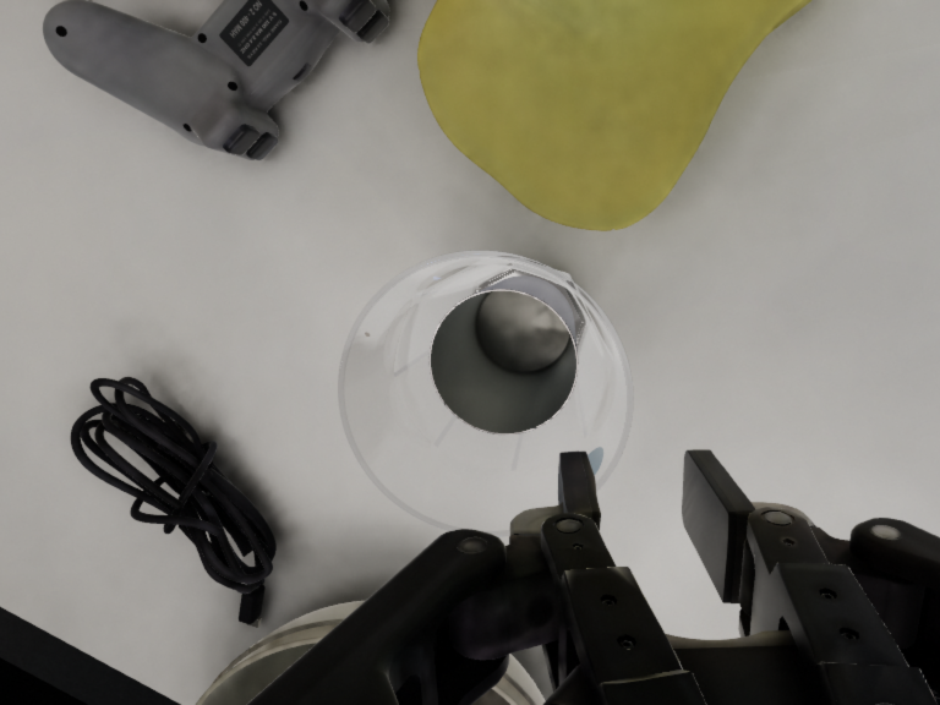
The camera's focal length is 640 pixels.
Please estimate how far the grey game controller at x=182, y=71 lies ahead of the gripper tips along its pointing axis. Tell me briefly.
6.3 in more.
I'm teleoperating. How do I nudge the gripper in its own frame to get to the spot at x=857, y=142? Answer in a sentence.
The spot at x=857, y=142 is 5.3 in right, 4.1 in up and 6.6 in forward.
The grey cup — how far ahead of the fingertips along the approach axis? Answer in a sentence.
The grey cup is 6.8 in ahead.
